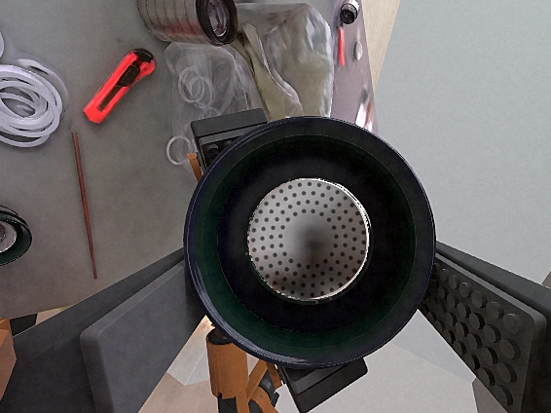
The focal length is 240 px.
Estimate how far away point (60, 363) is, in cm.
3.5
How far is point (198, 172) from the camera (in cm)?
13.4
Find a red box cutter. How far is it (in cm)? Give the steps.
Pixel: (101, 102)
Edge pixels: (86, 116), (147, 54)
Apparent size = √((147 − 86)² + (116 − 54)²) = 87 px
Real size ≈ 13.3 cm
Distance = focal length × real size ÷ apparent size = 240 × 13.3 ÷ 87 = 36.7 cm
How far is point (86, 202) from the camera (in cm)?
37.4
